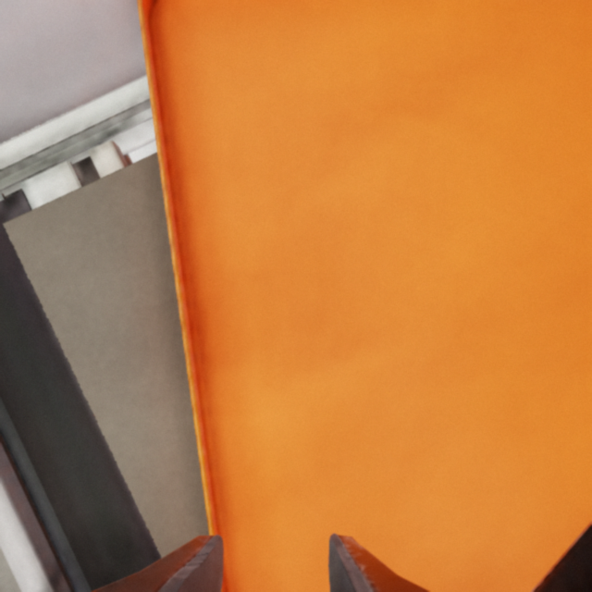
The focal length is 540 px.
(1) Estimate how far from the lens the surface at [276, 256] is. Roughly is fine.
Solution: 20 cm
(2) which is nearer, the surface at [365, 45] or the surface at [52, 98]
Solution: The surface at [365, 45]
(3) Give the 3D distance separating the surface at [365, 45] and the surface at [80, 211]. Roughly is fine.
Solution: 13 cm
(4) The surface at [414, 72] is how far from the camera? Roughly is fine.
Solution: 21 cm
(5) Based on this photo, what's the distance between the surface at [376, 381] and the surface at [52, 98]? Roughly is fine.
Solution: 19 cm
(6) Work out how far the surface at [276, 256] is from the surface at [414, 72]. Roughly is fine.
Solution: 9 cm
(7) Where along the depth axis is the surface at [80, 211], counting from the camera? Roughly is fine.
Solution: 20 cm
